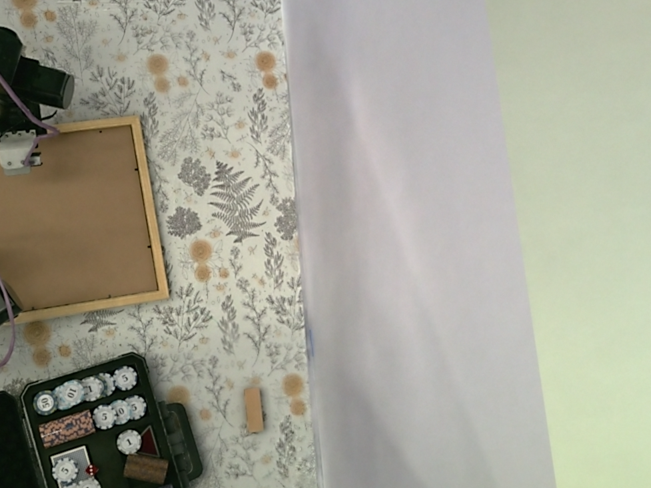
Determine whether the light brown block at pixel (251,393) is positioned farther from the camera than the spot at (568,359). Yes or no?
No

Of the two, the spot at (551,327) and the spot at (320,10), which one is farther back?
The spot at (551,327)

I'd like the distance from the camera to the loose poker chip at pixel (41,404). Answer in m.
1.6 m

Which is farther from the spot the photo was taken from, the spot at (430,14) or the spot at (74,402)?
The spot at (74,402)

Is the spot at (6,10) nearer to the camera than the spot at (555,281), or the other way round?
The spot at (6,10)

